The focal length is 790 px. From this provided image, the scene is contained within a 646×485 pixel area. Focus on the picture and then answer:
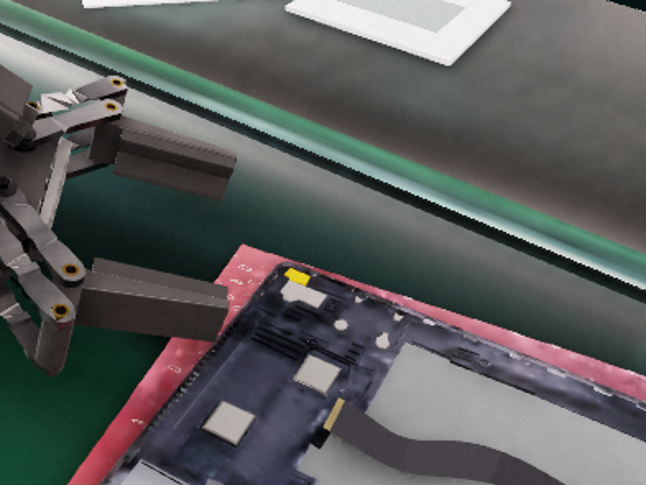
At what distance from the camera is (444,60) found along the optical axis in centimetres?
58.7

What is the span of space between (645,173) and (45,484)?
1.299ft

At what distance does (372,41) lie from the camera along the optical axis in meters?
0.607

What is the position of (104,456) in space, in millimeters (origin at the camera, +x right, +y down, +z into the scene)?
(-88, 86, 315)

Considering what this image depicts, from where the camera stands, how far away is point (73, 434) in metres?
0.327

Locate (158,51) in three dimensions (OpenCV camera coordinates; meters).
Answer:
(-0.117, -0.136, 0.567)

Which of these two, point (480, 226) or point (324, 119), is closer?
point (480, 226)

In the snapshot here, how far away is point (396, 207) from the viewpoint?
462 mm

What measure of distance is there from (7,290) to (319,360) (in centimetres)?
13.6

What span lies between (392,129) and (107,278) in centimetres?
26.8

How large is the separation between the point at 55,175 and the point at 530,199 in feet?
0.906

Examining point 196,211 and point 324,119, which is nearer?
point 196,211

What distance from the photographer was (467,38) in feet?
2.019

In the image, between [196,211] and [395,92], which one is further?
[395,92]

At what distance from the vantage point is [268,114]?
511mm

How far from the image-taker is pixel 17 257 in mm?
287

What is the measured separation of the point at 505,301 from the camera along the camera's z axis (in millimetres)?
411
